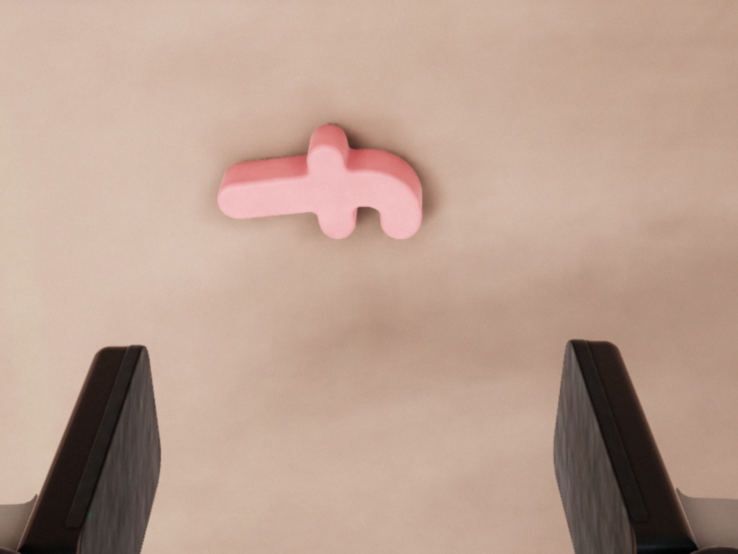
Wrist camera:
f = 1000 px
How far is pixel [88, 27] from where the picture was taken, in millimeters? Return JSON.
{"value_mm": 160}
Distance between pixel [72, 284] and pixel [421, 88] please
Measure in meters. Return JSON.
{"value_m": 0.077}
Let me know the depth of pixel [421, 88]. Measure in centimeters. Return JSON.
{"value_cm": 16.4}
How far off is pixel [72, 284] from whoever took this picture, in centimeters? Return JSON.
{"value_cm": 19.0}
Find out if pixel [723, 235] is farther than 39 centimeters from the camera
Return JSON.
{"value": false}
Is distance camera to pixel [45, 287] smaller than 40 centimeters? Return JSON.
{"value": true}
